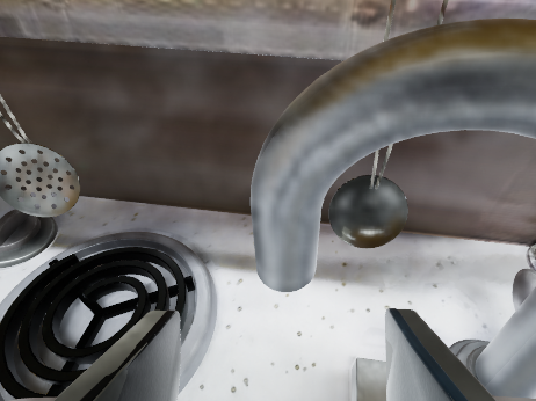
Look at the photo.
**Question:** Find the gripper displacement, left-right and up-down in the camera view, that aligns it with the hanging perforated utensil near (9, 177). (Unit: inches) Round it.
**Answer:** Left 6 inches, then up 2 inches.

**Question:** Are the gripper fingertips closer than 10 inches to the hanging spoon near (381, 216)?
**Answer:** Yes.

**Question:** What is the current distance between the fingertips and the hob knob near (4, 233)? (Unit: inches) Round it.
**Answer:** About 10 inches.

